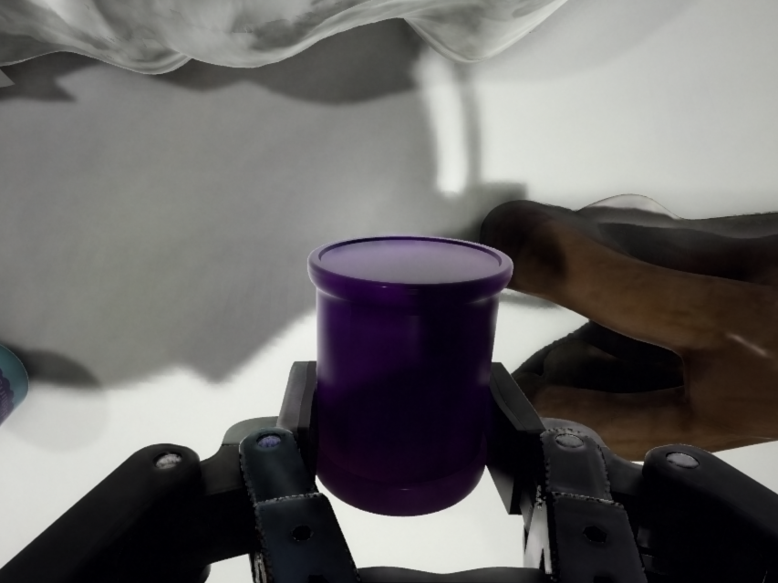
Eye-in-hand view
How wide does the purple container seen at (408,391) measure? (Unit: meters) 0.039
Can you estimate how long the purple container seen at (408,391) is? (Unit: meters) 0.062
distance from camera to the purple container seen at (408,391)? (Unit: meters) 0.108
